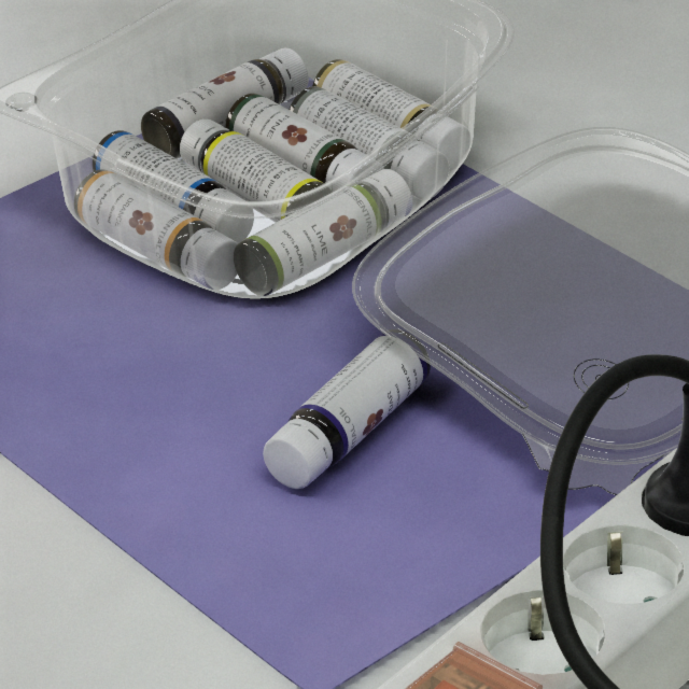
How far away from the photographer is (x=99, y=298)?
1.051 metres

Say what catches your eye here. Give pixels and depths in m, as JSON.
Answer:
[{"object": "white vial", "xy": [382, 375], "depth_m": 0.963}]

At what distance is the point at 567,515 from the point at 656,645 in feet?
0.348

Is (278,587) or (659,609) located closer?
(659,609)

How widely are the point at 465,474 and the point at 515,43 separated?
1.047ft

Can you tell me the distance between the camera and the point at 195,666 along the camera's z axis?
2.874 feet

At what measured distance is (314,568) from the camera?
35.89 inches

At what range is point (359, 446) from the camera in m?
0.967

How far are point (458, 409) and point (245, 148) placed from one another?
17.0cm

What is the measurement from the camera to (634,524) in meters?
0.863

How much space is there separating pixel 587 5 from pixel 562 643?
523 mm

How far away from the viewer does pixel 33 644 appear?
88.8 cm

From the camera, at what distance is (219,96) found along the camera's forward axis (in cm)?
112.7

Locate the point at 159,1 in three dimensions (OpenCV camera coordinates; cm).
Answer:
(-8.8, -16.3, 125.6)

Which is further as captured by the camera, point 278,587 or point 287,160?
point 287,160

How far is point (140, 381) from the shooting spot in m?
1.005

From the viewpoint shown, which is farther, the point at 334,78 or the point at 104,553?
the point at 334,78

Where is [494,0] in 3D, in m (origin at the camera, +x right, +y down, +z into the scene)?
(0.071, -0.162, 1.244)
